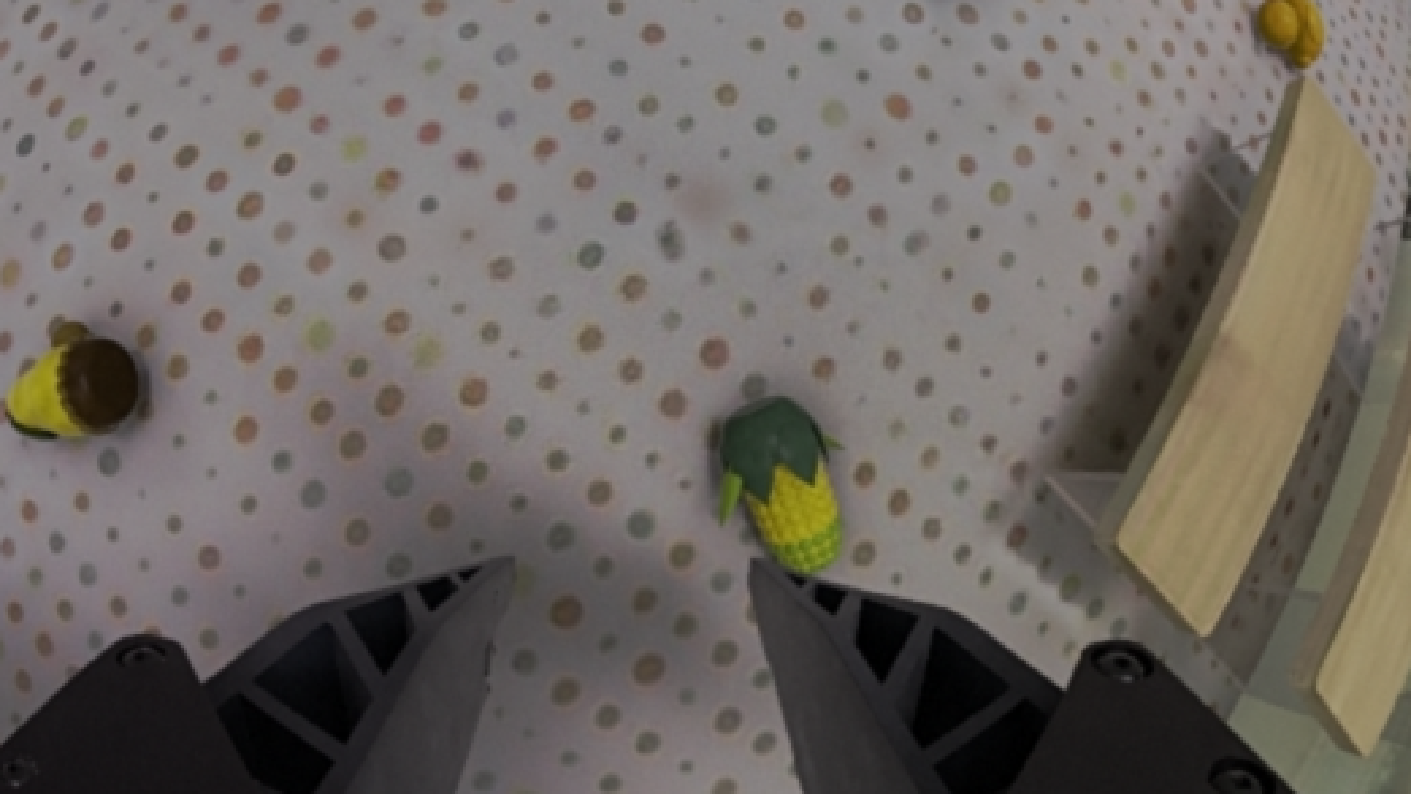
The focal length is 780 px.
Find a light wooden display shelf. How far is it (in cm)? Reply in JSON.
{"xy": [1195, 453], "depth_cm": 17.4}
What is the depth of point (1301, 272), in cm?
18.5
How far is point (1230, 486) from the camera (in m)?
0.17
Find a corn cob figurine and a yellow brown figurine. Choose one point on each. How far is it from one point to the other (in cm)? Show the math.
Corn cob figurine: at (802, 518), depth ≈ 20.0 cm
Yellow brown figurine: at (58, 383), depth ≈ 17.5 cm
Offset across the image ≈ 20.5 cm
Depth offset = 20.0 - 17.5 = 2.5 cm
Straight-line distance = sqrt(offset across the image^2 + depth offset^2) = sqrt(20.5^2 + 2.5^2) = 20.7 cm
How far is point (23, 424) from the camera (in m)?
0.19
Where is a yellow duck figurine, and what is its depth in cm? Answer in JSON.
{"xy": [1301, 39], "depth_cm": 24.7}
